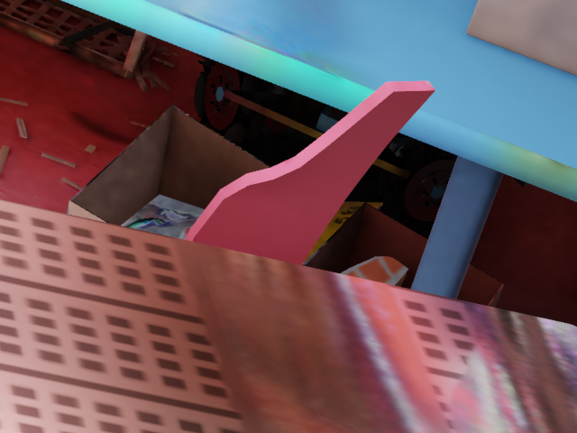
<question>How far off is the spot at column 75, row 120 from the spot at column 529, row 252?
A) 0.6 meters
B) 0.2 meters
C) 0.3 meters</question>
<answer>A)</answer>
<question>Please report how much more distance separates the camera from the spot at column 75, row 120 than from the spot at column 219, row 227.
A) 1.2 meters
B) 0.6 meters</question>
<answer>A)</answer>
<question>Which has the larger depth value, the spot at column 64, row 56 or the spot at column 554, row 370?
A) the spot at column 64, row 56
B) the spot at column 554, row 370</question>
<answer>A)</answer>
